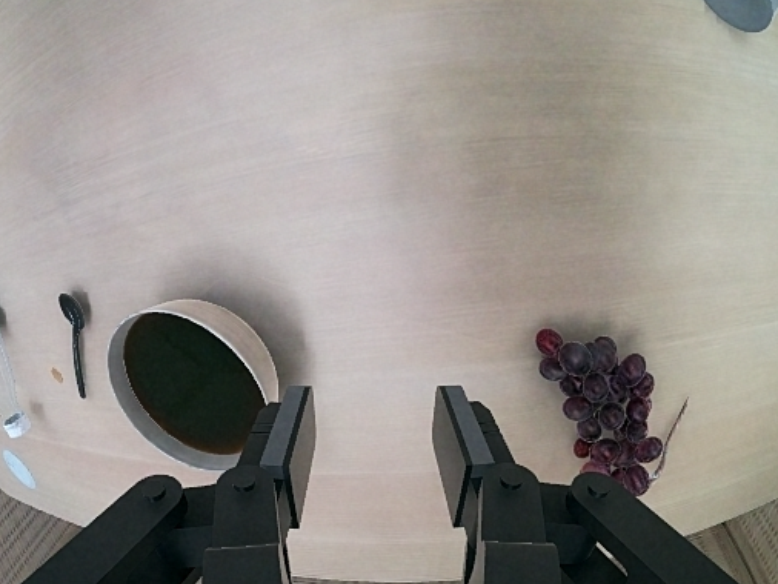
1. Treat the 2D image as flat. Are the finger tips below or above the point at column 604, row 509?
Above.
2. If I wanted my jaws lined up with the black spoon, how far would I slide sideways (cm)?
25.0 cm left.
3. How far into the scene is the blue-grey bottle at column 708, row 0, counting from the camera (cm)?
~13.2 cm.
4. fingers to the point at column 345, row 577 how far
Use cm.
~35.7 cm.
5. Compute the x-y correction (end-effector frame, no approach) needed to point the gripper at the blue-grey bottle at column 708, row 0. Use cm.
21.0 cm right, then 20.3 cm up.
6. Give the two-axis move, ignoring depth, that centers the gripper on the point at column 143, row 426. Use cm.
15.5 cm left, then 8.9 cm down.
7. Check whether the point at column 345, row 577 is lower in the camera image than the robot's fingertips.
Yes.
